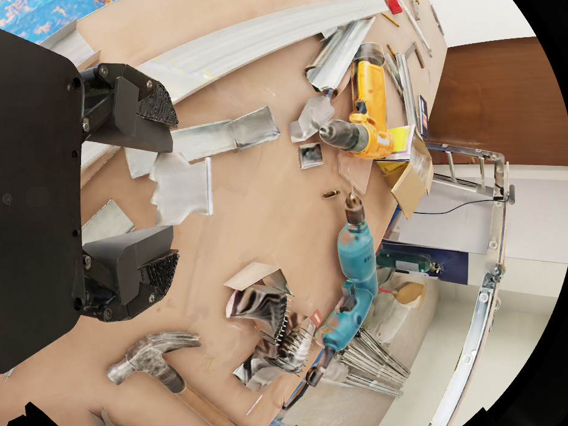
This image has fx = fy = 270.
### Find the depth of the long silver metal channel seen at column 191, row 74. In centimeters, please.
22.4 cm

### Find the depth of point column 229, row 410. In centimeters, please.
32.6 cm

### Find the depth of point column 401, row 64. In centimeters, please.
58.0 cm

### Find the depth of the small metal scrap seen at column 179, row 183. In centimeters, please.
18.3 cm

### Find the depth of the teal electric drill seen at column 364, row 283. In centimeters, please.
45.6 cm

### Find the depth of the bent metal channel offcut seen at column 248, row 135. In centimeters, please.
29.6 cm

